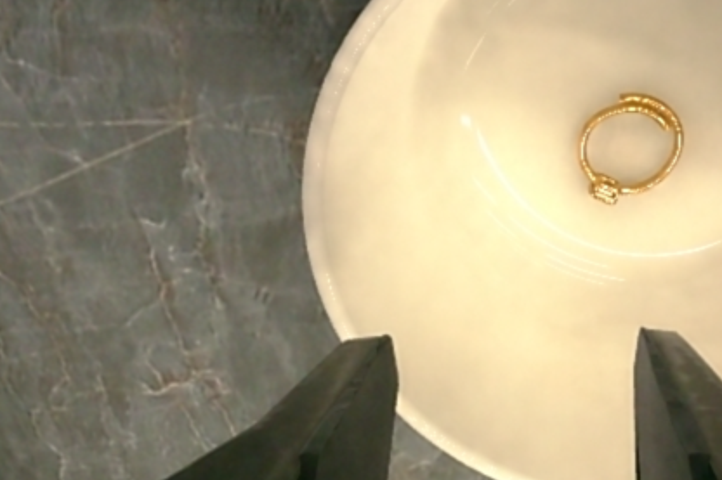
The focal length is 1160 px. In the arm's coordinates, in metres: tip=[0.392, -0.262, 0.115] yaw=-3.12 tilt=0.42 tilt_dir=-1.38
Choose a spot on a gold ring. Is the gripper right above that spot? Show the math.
Gold ring: pixel (639, 103)
Spot straight below the gripper: (551, 53)
Gap right in the picture ≈ 0.018 m
Gap up in the picture ≈ -0.009 m
Picture right, in the arm's axes = (cos(yaw), sin(yaw)) = (cos(-3.12), sin(-3.12)) = (-1.000, -0.022)
Picture up, in the arm's axes = (-sin(yaw), cos(yaw)) = (0.022, -1.000)
Move = gap right * picture right + gap up * picture up = 0.018 * (-1.000, -0.022) + (-0.009) * (0.022, -1.000) = (-0.018, 0.009) m
Goal = tip + move = (0.392, -0.262) + (-0.018, 0.009) = (0.374, -0.253) m
Length of the move = sqrt((-0.018)^2 + 0.009^2) = 0.02012 m
Lined up (within 0.02 m)? 0.02012 >= 0.02, so no
